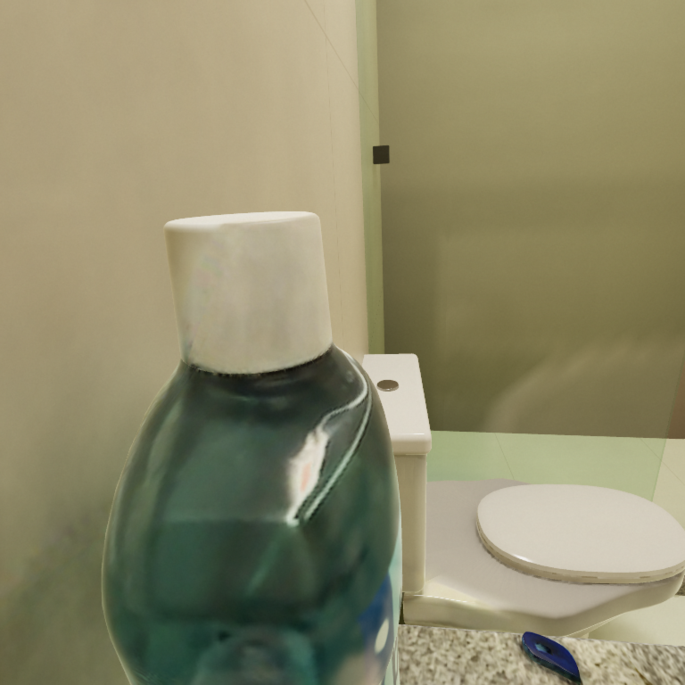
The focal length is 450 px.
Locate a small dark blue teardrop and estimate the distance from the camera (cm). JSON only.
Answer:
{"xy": [534, 647], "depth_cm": 25.1}

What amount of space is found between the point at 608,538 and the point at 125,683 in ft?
3.270

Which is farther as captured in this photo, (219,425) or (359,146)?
(359,146)

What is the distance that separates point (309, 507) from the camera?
96 mm

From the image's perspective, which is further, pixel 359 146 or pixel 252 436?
pixel 359 146

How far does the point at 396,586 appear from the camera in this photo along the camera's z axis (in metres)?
0.109

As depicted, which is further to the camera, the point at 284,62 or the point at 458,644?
the point at 284,62

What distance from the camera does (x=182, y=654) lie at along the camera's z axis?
8.7cm

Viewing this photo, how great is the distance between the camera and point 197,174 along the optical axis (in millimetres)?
213

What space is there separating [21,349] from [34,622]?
7.2 centimetres

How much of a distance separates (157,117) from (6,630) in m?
0.174

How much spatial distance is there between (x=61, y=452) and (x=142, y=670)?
65mm

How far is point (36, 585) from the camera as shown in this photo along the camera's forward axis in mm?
119

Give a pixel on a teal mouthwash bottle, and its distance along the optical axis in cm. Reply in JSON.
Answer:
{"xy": [243, 596], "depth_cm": 8.8}

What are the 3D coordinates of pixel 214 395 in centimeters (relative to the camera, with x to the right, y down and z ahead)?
(-3.2, 1.3, 11.1)

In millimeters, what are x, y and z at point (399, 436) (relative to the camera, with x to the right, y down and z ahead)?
(90, 150, 717)

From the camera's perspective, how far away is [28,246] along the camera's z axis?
0.118 meters

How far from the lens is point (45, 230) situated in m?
0.123

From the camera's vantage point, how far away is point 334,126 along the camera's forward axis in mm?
617
